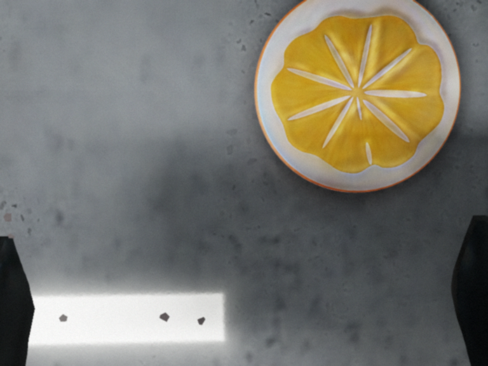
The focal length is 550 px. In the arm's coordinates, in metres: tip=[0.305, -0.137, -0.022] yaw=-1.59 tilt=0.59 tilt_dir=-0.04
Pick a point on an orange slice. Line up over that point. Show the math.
Orange slice: pixel (351, 133)
Going straight down, the gripper lands at: (241, 222)
Error right in the picture ≈ 0.030 m
Error up in the picture ≈ 0.026 m
Picture right, in the arm's axes = (cos(yaw), sin(yaw)) = (cos(-1.59), sin(-1.59)) = (-0.019, -1.000)
Picture up, in the arm's axes = (-sin(yaw), cos(yaw)) = (1.000, -0.019)
Move = error right × picture right + error up × picture up = 0.030 × (-0.019, -1.000) + 0.026 × (1.000, -0.019) = (0.025, -0.030) m
New position = tip + move = (0.305, -0.137) + (0.025, -0.030) = (0.330, -0.167) m
Length of the move = √(0.025² + (-0.030)²) = 0.039 m
Lined up before the move (within 0.02 m)? 0.039 ≥ 0.02, so no
